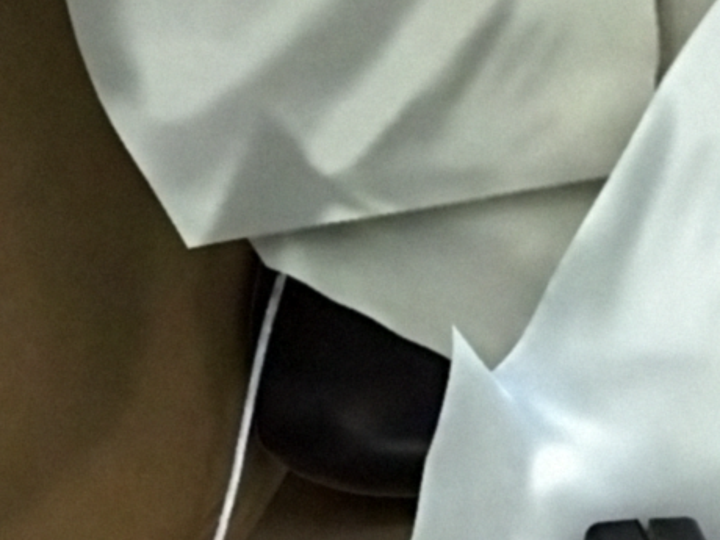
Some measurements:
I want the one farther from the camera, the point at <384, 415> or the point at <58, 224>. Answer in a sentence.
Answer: Comparing the point at <384, 415> with the point at <58, 224>, the object at greater depth is the point at <384, 415>.
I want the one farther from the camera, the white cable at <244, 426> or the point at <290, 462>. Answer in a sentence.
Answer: Comparing the white cable at <244, 426> with the point at <290, 462>, the object at greater depth is the point at <290, 462>.
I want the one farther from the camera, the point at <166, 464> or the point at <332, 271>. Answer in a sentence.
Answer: Comparing the point at <166, 464> with the point at <332, 271>, the object at greater depth is the point at <166, 464>.
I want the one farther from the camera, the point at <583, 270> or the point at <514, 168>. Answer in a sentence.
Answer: Comparing the point at <583, 270> with the point at <514, 168>, the object at greater depth is the point at <514, 168>.
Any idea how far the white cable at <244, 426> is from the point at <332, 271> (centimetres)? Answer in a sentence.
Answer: A straight line from the white cable at <244, 426> to the point at <332, 271> would be 30.5 centimetres long.
